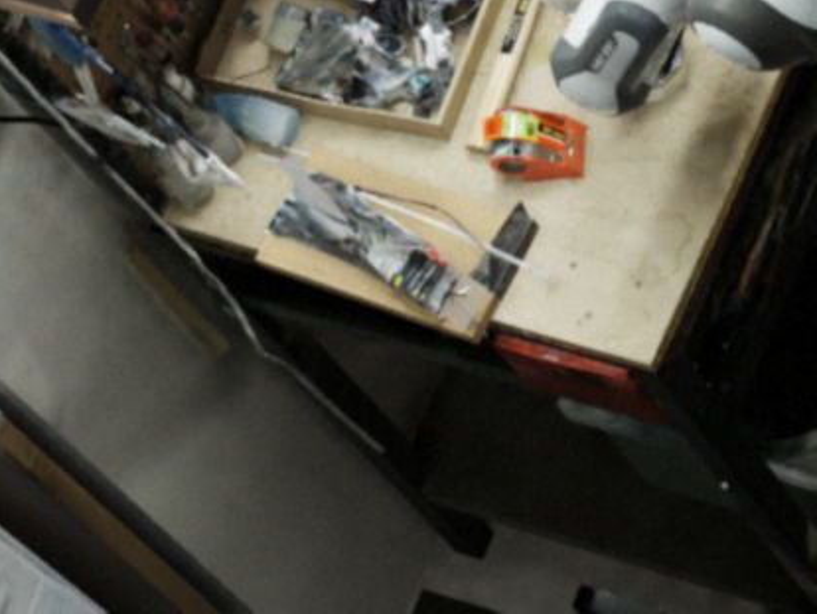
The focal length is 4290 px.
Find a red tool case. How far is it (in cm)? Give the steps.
Position in the image: (555, 368)
Opposite edges: (501, 356), (652, 399)
Size in pixels = √((652 − 501)² + (399 − 356)²) = 157 px
Actual size ≈ 16.4 cm
Distance from the camera = focal length × actual size / size in pixels = 4290 × 16.4 / 157 = 448.1 cm
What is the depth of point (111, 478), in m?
4.639
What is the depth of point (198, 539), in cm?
482.1
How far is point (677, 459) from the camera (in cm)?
481.0
